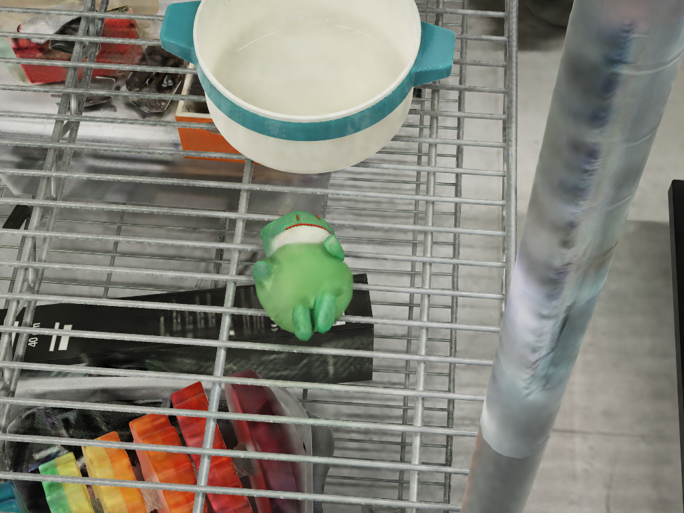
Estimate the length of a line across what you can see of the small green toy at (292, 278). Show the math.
Physical size ≈ 4.9 cm
Opposite edges: (256, 294), (344, 257)
Apparent size = √((344 - 256)² + (294 - 257)²) = 95 px
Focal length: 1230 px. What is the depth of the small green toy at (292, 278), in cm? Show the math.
Depth = focal length · physical size / apparent size = 1230 · 4.9 / 95 = 63.4 cm
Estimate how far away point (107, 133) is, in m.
1.223
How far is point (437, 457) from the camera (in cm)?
137.9
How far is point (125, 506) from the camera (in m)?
0.962
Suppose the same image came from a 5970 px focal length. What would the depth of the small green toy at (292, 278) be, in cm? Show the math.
Depth = focal length · physical size / apparent size = 5970 · 4.9 / 95 = 307.9 cm
